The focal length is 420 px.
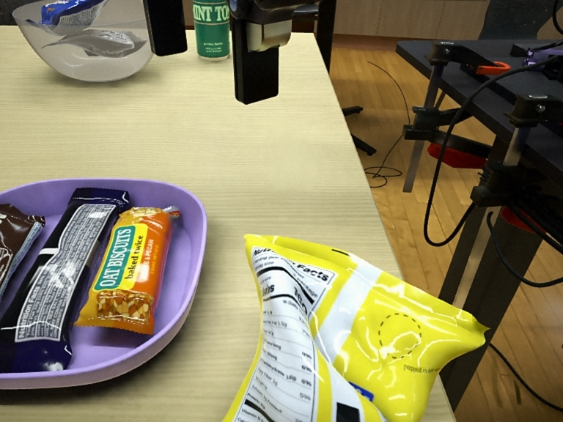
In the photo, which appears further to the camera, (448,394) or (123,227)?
(448,394)

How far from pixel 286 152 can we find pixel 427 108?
0.251m

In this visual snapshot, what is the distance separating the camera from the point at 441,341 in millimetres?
184

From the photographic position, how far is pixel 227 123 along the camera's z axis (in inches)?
20.36

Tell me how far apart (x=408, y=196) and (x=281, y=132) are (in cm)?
128.8

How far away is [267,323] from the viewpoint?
19.5 cm

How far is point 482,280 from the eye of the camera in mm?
620

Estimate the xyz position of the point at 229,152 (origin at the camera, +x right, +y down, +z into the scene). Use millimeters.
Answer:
(-57, -65, 460)

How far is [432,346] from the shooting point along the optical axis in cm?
18.4

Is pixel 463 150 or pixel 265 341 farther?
pixel 463 150

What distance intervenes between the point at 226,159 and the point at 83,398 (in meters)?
0.272

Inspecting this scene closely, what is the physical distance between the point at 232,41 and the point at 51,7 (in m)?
0.537

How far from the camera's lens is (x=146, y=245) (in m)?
0.289

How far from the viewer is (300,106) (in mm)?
566

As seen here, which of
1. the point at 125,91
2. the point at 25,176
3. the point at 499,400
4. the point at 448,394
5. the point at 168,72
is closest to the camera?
the point at 25,176

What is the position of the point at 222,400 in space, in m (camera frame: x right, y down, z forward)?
(-0.033, 0.106, 0.234)

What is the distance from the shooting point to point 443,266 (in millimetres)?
1364
